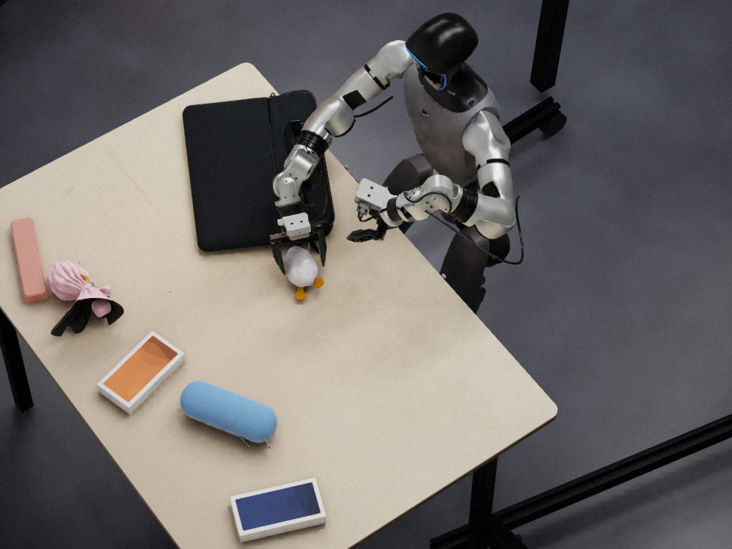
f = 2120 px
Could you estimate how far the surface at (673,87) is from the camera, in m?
5.75 m
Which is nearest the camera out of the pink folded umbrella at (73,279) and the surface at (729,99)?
the pink folded umbrella at (73,279)
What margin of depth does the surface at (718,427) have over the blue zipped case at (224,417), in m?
0.80 m
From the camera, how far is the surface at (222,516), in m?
4.14 m
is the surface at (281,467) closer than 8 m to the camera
yes
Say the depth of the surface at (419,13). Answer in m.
5.89 m
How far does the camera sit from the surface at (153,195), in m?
4.59 m
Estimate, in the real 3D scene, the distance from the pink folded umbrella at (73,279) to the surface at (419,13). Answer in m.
1.85 m
